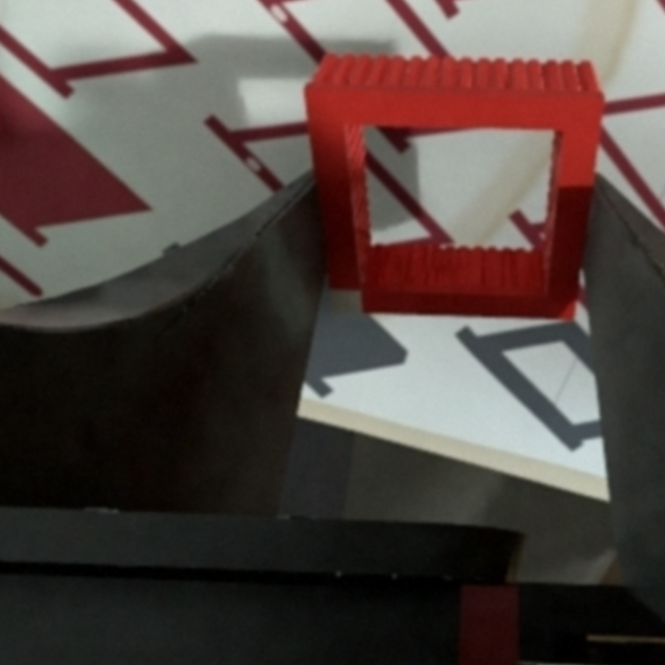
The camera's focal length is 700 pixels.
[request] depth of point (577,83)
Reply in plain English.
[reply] In camera coordinates, point (577,83) has a depth of 11.9 centimeters.
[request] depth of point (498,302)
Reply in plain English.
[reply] In camera coordinates, point (498,302) has a depth of 15.3 centimeters.
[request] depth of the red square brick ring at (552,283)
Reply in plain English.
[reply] In camera coordinates, the red square brick ring at (552,283) has a depth of 14.6 centimeters.
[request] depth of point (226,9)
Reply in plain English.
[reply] In camera coordinates, point (226,9) has a depth of 18.7 centimeters.
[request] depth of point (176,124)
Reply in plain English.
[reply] In camera coordinates, point (176,124) has a depth of 20.8 centimeters.
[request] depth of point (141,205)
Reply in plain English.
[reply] In camera coordinates, point (141,205) has a depth of 22.4 centimeters.
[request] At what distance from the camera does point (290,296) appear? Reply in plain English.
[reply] Seen from the camera, point (290,296) lies at a depth of 13.0 centimeters.
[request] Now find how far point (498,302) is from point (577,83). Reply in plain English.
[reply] Point (498,302) lies at a distance from point (577,83) of about 5.2 centimeters.
